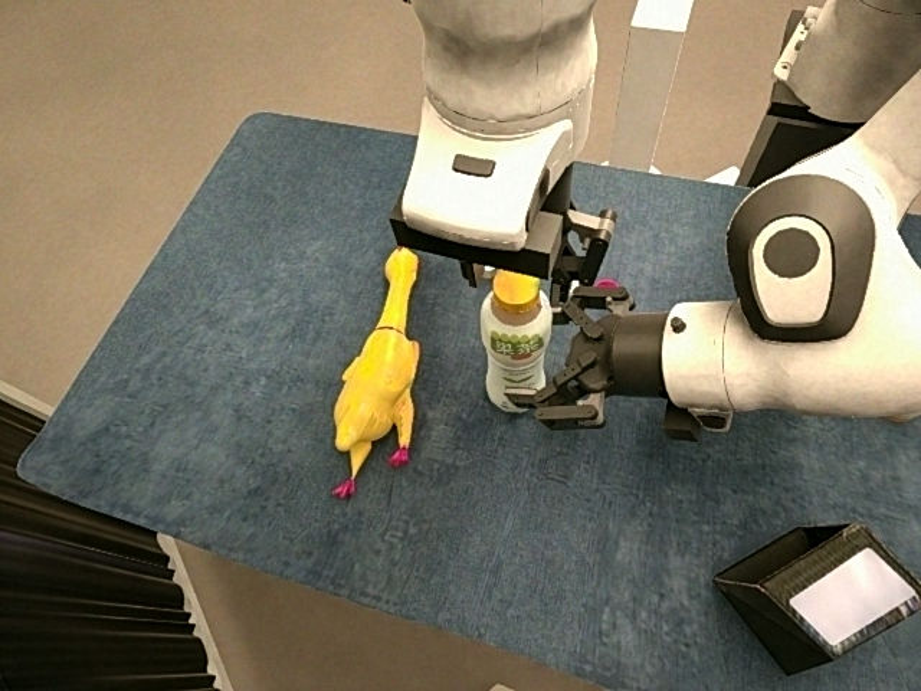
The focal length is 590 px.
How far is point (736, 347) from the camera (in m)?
0.43
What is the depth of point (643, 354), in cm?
48.1
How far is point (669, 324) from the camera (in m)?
0.47
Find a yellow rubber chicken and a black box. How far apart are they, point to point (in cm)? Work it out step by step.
Yellow rubber chicken: at (389, 393), depth ≈ 62.0 cm
Black box: at (832, 606), depth ≈ 44.7 cm
Gap in the image plane ≈ 38.6 cm
Depth gap = 62.0 − 44.7 = 17.3 cm
Total distance = √(gap in the image plane² + depth gap²) = √(38.6² + 17.3²) = 42.3 cm
